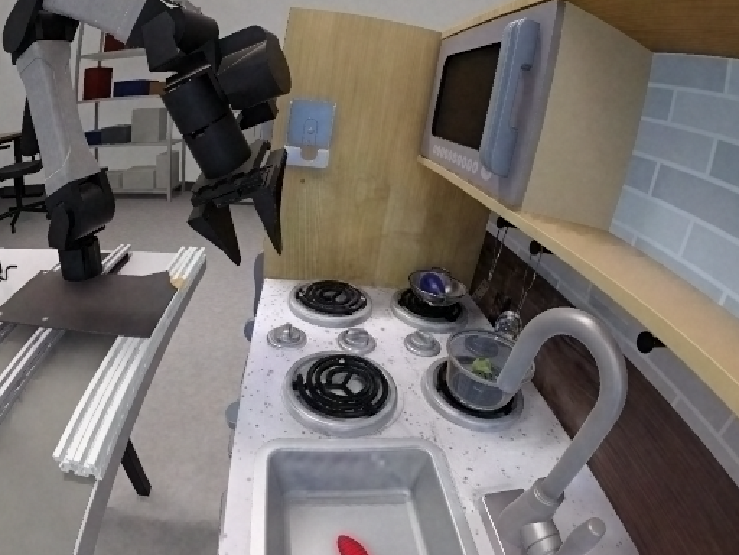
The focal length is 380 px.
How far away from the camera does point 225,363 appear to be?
1298 millimetres

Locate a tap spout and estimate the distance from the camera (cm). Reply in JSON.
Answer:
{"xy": [611, 395], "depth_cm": 18.9}

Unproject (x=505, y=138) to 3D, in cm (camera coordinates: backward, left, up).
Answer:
(-30.1, -11.8, 12.4)

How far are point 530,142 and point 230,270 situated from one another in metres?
1.911

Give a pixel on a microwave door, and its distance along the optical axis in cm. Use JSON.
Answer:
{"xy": [516, 83], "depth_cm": 28.0}

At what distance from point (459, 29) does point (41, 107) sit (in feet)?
1.792

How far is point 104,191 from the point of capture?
38.5 cm

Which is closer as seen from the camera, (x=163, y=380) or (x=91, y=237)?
(x=91, y=237)

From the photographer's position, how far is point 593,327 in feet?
0.673

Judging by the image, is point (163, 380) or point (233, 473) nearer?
point (233, 473)

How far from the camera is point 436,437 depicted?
0.373 metres

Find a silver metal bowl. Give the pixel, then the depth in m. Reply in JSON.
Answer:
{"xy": [453, 294], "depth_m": 0.623}

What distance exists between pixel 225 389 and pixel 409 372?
926mm

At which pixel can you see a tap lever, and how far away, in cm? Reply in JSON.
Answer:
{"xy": [595, 526], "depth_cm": 17.7}

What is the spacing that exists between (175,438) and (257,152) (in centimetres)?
95.3

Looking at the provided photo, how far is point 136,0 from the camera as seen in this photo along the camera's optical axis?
0.803 feet

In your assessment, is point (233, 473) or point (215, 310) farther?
point (215, 310)

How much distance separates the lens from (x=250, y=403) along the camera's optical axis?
1.232ft

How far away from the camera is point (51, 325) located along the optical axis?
30.5cm

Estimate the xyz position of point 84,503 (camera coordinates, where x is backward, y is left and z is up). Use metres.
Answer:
(-0.177, 0.203, -0.154)

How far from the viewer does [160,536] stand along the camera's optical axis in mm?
658
